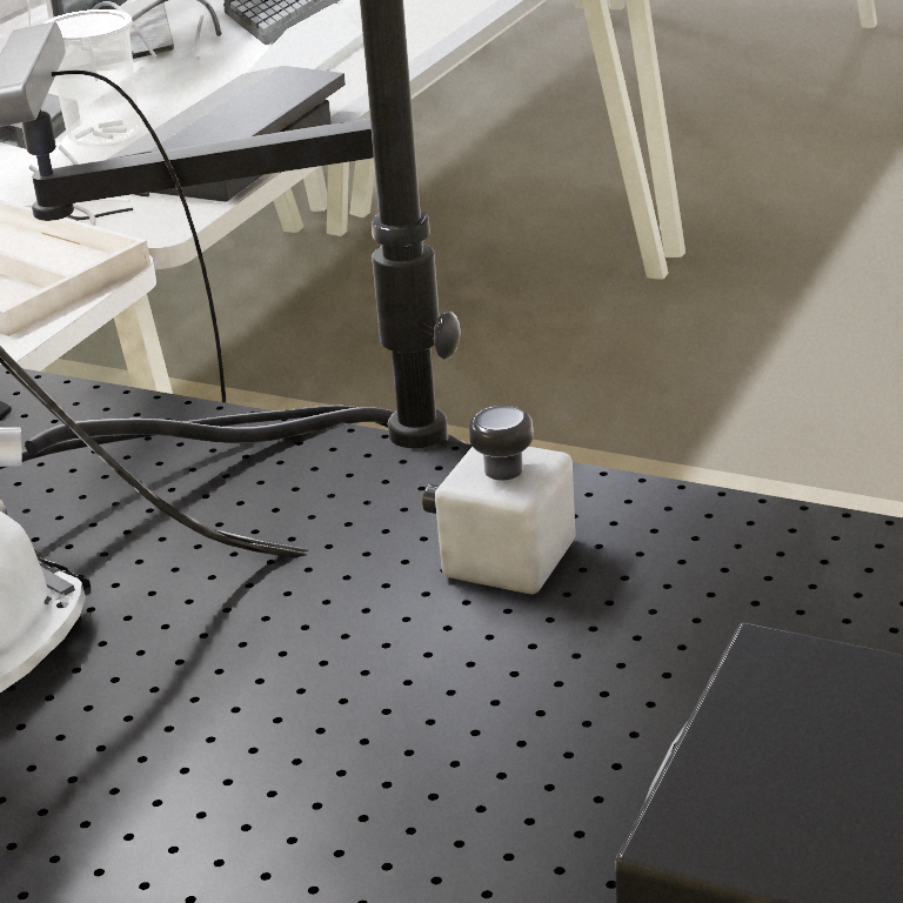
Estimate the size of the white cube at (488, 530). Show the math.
Actual size ~ 10.5 cm
Edges: (456, 579), (542, 449)
Size in the image = sqrt((542 - 456)**2 + (579 - 449)**2) = 156 px
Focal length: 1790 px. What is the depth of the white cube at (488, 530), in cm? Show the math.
Depth = focal length * actual size / size in the image = 1790 * 10.5 / 156 = 120.5 cm
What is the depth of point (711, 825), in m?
0.88
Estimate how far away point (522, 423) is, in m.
1.16
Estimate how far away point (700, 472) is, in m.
2.80
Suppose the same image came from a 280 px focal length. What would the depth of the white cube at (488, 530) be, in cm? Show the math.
Depth = focal length * actual size / size in the image = 280 * 10.5 / 156 = 18.8 cm
